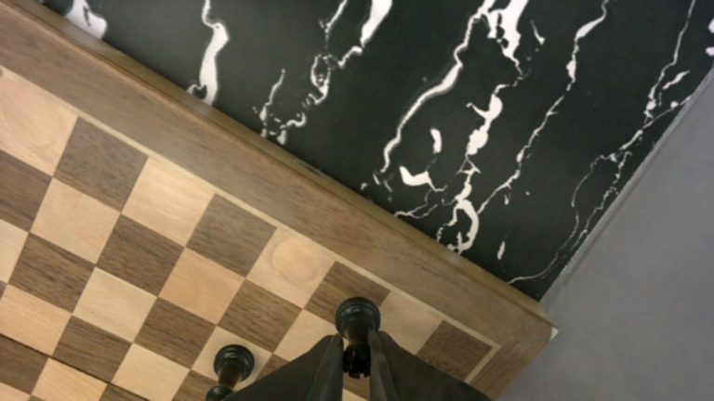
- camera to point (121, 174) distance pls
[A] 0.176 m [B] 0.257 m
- A
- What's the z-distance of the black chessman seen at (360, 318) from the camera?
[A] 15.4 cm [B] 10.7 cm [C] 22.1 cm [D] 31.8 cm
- A
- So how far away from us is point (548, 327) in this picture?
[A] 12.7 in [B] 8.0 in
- B
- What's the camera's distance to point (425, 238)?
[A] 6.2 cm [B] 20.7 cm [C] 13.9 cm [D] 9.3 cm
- B
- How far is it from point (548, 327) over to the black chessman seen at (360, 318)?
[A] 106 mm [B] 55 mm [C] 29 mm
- A
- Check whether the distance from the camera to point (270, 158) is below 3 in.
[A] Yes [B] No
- B
